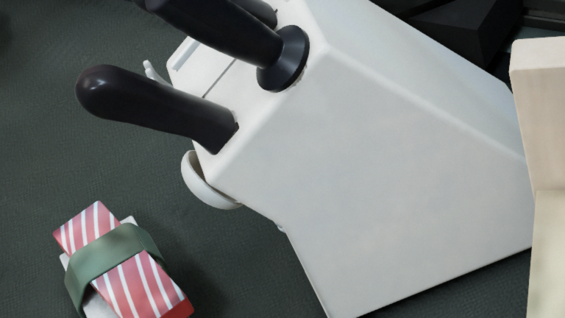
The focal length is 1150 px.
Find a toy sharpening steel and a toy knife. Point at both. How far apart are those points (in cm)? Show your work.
Toy sharpening steel: at (288, 43), depth ≈ 36.9 cm
Toy knife: at (155, 105), depth ≈ 36.7 cm
Gap in the image plane ≈ 4.7 cm
Depth gap = 36.9 − 36.7 = 0.2 cm
Straight-line distance = √(gap in the image plane² + depth gap²) = √(4.7² + 0.2²) = 4.7 cm
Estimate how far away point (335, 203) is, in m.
0.41
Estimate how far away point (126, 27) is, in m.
0.64
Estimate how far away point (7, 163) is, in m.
0.59
